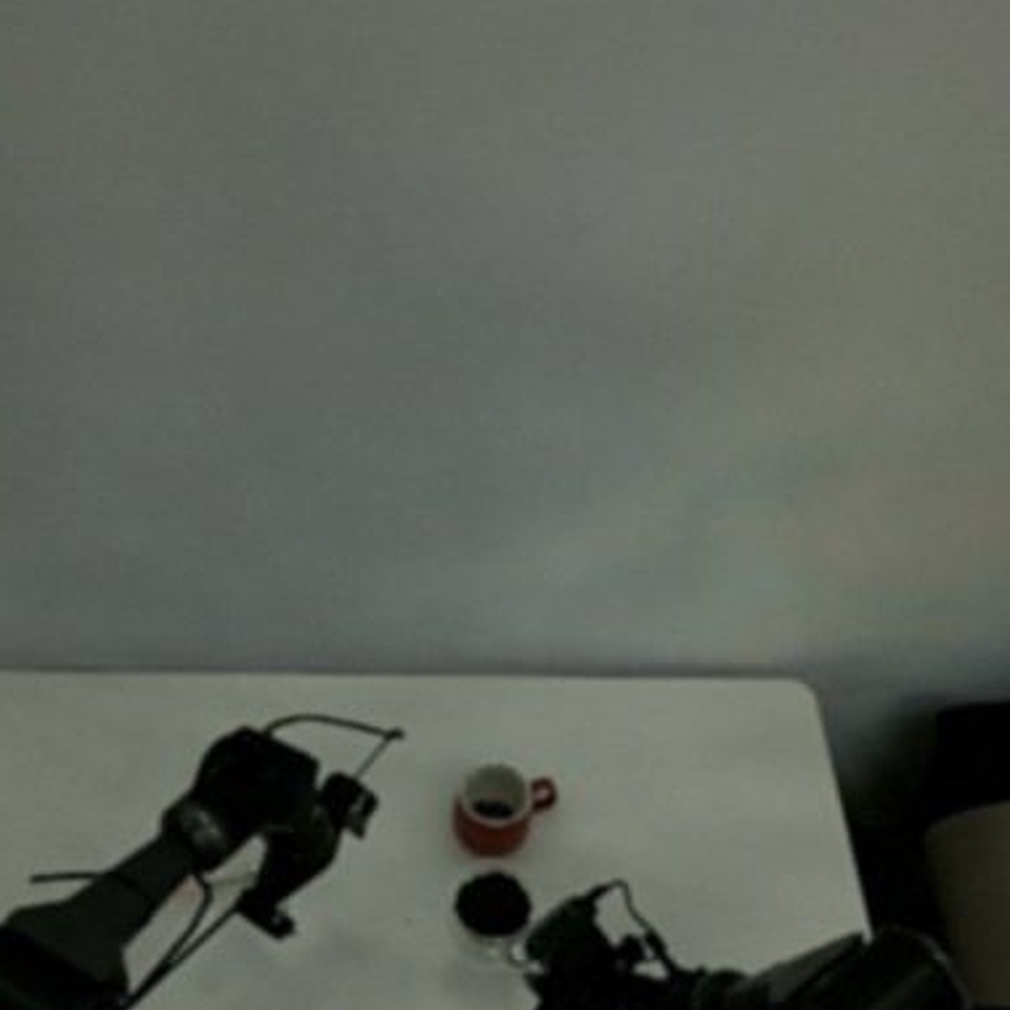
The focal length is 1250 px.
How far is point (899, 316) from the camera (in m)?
1.163
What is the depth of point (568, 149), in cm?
103.3
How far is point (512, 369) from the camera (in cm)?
122.1
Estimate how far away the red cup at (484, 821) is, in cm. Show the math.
Real span ≈ 11.0 cm
Edges: (464, 850), (521, 773)
Span in the image = √((521 - 464)² + (850 - 773)²) = 96 px
Depth = focal length · real span / span in the image = 1250 · 11.0 / 96 = 143.2 cm
